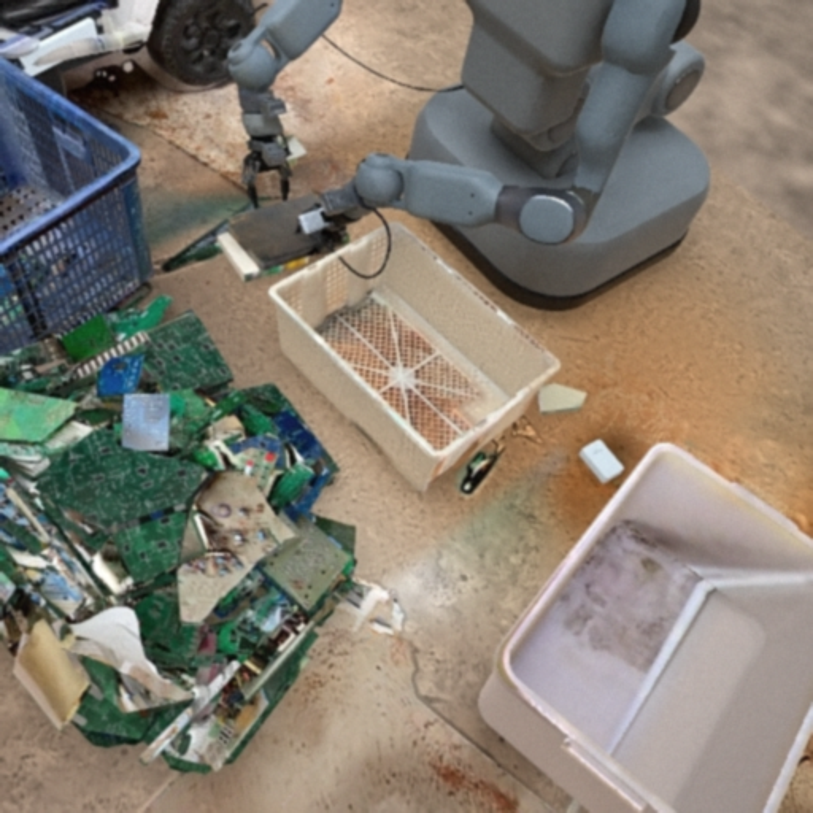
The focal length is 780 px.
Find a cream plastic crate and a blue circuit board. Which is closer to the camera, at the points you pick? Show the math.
Cream plastic crate: at (388, 353), depth ≈ 164.7 cm
Blue circuit board: at (119, 377), depth ≈ 135.7 cm
Comparison: 135.7 < 164.7
Answer: blue circuit board
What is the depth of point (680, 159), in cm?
178.7
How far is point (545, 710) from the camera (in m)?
1.05
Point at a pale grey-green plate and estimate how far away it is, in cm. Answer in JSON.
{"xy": [548, 397], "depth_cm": 164.9}
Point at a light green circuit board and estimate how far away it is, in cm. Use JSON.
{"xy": [26, 413], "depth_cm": 128.8}
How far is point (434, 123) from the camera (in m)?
1.73
